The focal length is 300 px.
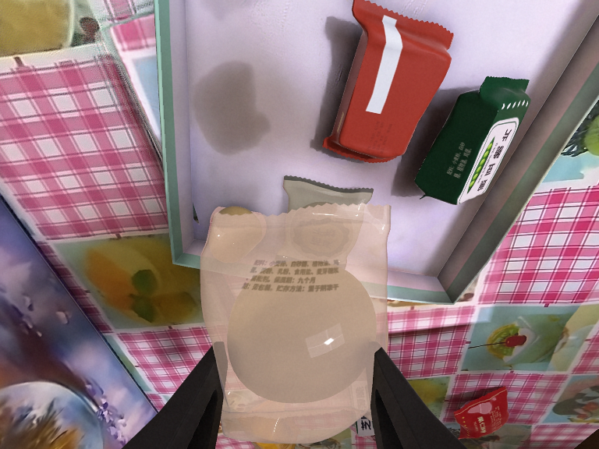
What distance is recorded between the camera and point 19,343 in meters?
0.247

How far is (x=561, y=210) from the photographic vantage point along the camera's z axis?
0.777 feet

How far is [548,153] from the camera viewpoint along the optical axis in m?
0.184

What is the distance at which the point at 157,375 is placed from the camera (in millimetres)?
367

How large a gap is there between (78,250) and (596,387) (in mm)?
590

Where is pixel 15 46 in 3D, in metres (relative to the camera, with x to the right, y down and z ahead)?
(-0.167, -0.105, 0.175)

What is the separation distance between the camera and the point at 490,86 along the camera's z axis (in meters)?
0.159

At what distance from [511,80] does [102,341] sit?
16.50 inches

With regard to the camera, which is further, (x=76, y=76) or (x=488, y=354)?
(x=488, y=354)

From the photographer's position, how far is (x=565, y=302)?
0.286 meters

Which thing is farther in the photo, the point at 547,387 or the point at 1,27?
the point at 547,387

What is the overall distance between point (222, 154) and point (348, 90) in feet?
0.311

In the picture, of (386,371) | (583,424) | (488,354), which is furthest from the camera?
(583,424)

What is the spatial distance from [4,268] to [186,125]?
19.0cm

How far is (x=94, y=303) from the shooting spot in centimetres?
29.9

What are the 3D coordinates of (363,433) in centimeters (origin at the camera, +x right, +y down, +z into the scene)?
(7.4, 24.2, 34.6)

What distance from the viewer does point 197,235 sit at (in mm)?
249

